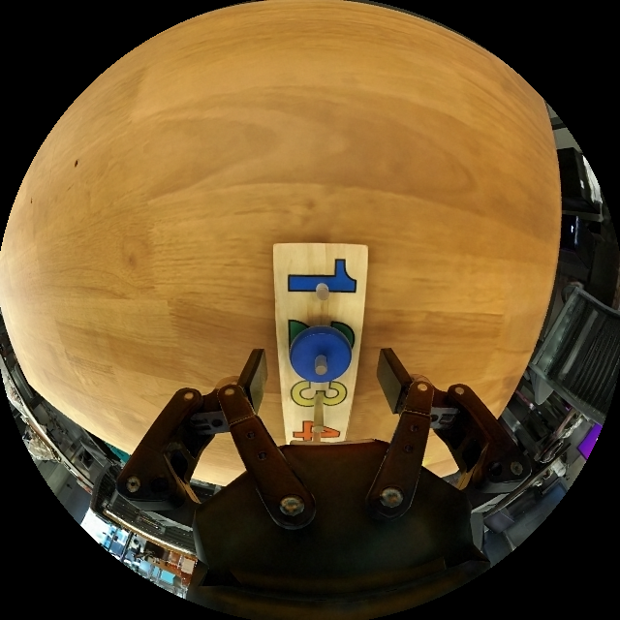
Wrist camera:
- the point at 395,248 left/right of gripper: Right
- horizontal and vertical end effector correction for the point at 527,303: Right 21 cm and up 3 cm
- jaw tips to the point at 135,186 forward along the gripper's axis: 1 cm
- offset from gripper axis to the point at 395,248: Right 5 cm and up 7 cm
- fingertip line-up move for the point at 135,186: Left 14 cm and up 13 cm
